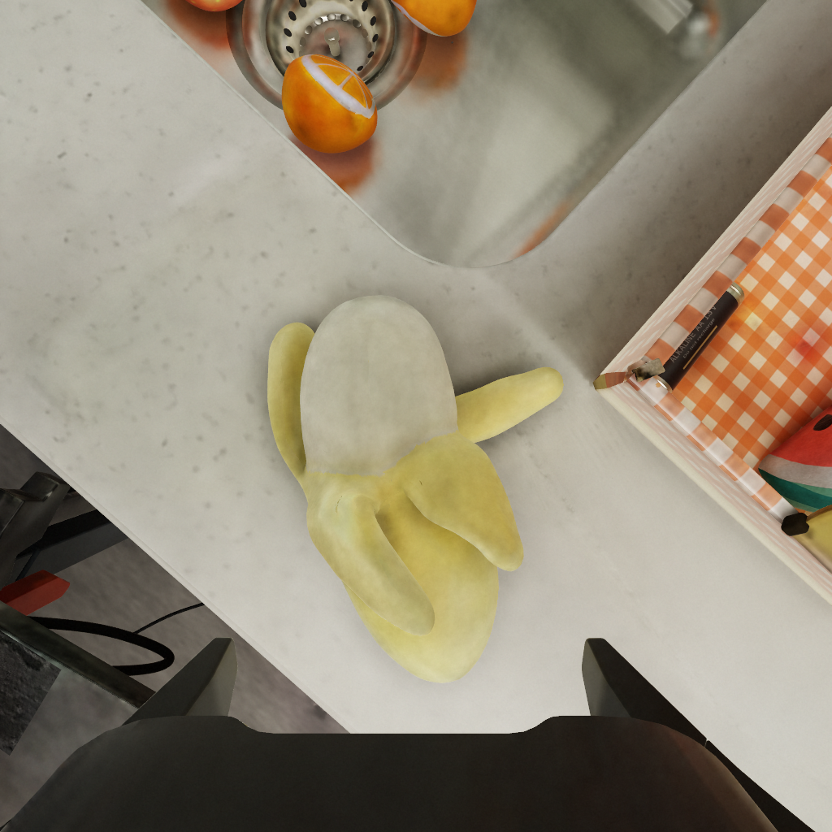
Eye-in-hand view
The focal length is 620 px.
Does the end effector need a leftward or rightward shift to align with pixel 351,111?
Left

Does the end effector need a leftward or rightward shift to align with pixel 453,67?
Right

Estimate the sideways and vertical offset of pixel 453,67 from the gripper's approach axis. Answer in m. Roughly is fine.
0.03m right, 0.16m up

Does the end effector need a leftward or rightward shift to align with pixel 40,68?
Left

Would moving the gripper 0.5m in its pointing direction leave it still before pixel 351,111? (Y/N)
N

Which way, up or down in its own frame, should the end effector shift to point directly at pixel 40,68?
Up

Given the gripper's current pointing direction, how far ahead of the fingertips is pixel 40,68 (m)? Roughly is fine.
0.15m

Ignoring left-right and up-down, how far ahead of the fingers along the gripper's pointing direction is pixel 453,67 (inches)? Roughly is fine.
13in

